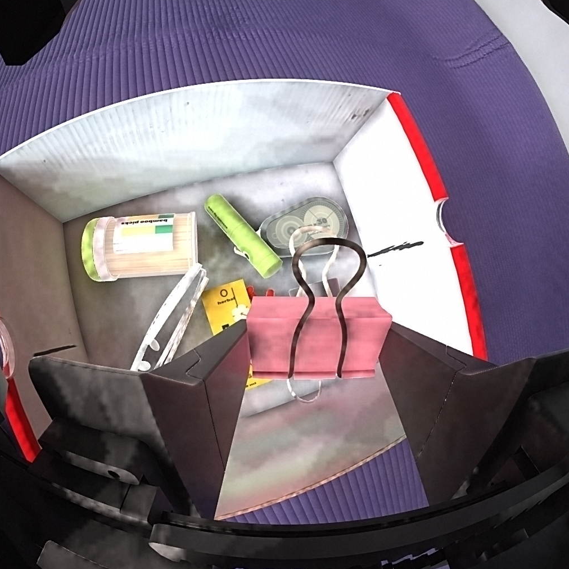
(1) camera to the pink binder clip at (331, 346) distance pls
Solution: 3.9 inches
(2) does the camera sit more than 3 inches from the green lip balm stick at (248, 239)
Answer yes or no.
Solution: yes
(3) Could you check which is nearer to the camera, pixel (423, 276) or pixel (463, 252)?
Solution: pixel (463, 252)
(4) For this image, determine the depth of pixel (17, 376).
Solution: 3.4 inches
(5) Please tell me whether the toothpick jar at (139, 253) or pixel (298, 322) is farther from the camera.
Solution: the toothpick jar at (139, 253)
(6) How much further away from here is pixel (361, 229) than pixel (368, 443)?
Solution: 4.3 inches
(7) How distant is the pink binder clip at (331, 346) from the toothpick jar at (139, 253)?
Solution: 5.1 inches
